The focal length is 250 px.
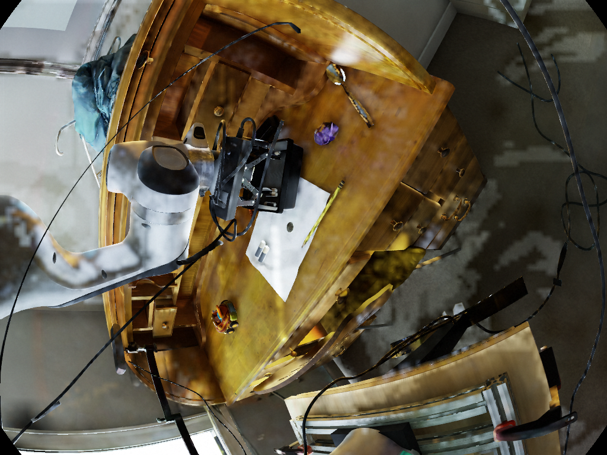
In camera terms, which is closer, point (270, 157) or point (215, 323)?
point (270, 157)

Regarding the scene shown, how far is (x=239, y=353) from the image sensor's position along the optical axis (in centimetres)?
74.1

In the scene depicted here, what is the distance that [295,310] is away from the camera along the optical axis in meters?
0.555

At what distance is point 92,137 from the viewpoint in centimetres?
39.9

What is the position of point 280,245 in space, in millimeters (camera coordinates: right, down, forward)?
(-55, 44, 602)

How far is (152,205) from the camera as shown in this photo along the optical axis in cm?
26.3

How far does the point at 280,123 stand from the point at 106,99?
0.382 metres

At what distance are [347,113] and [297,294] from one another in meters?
0.409

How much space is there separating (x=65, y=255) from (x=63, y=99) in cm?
61.4

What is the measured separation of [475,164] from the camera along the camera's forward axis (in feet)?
1.994

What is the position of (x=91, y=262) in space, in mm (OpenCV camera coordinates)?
(-265, 43, 231)

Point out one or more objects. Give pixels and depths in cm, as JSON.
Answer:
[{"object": "wooden drawer", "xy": [168, 314], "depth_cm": 77.9}, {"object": "wooden chair", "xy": [331, 343], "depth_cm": 42.8}]

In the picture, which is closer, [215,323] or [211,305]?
[215,323]

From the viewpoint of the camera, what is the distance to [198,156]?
14.69 inches

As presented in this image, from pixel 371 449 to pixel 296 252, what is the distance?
0.429 meters

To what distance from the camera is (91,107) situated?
324mm

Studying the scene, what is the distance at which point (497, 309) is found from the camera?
688mm

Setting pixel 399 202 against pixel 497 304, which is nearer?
pixel 399 202
